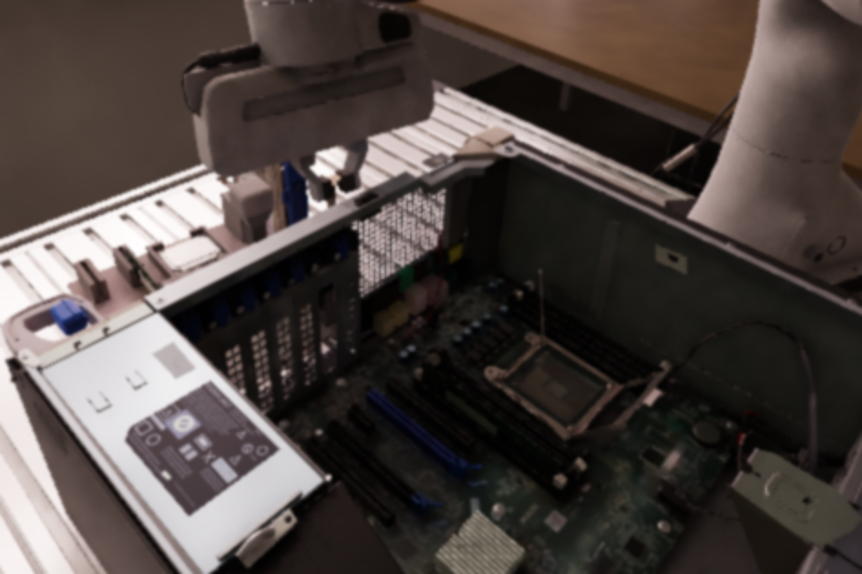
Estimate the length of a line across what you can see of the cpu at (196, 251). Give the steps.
True span ≈ 4.9 cm
Opposite edges: (166, 264), (214, 245)
Span in pixels = √((214 − 166)² + (264 − 245)²) = 52 px
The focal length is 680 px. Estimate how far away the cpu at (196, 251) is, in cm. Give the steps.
Depth = focal length × true span / span in pixels = 680 × 4.9 / 52 = 64.1 cm
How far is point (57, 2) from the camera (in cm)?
173.3
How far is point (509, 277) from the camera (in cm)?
68.7
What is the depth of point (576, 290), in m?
0.637
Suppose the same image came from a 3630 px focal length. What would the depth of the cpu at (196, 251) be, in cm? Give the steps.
Depth = focal length × true span / span in pixels = 3630 × 4.9 / 52 = 342.1 cm
